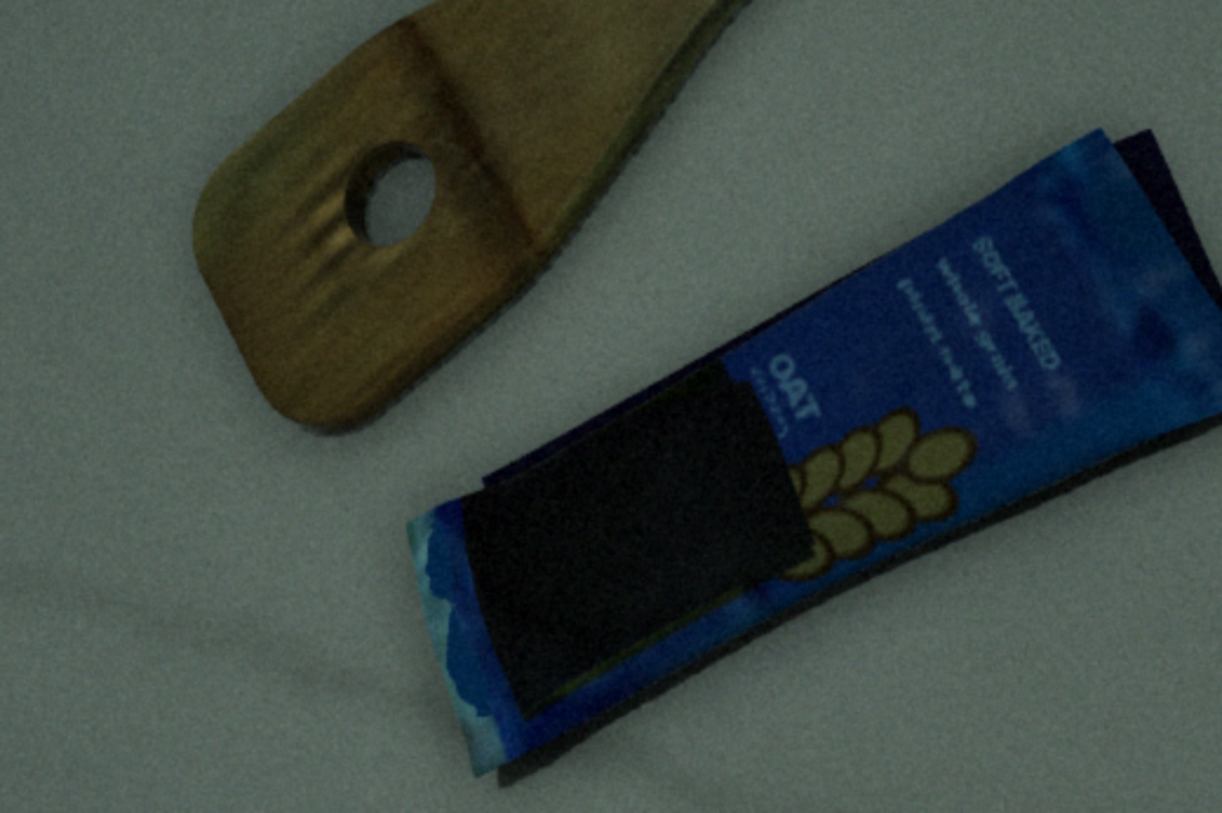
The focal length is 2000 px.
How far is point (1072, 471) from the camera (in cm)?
29.5
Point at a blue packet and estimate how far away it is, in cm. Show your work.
Location: (1056, 280)
Opposite edges: (430, 629), (1203, 248)
Size in pixels = sqrt((1203 - 430)^2 + (629 - 248)^2) = 862 px
Real size: about 13.7 cm
Distance from the camera = focal length * real size / size in pixels = 2000 * 13.7 / 862 = 31.8 cm
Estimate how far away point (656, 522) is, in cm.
31.9
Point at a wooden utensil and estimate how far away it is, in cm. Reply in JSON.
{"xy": [504, 123], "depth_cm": 35.0}
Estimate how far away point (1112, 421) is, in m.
0.290
